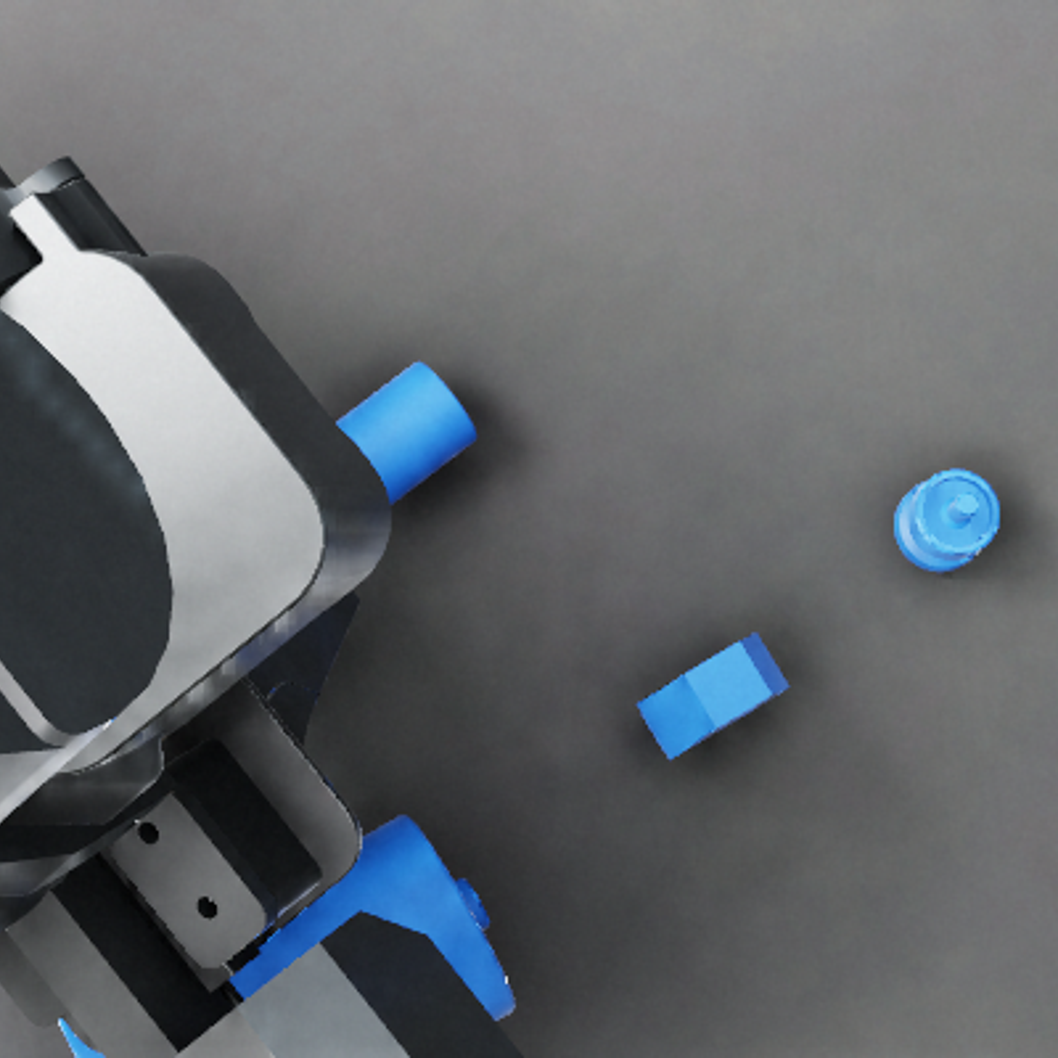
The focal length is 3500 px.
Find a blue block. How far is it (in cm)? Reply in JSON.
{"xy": [747, 662], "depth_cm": 51.7}
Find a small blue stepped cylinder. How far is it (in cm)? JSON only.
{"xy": [942, 532], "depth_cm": 53.8}
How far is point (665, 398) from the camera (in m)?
0.548
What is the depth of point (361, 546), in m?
0.406
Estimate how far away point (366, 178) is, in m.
0.547
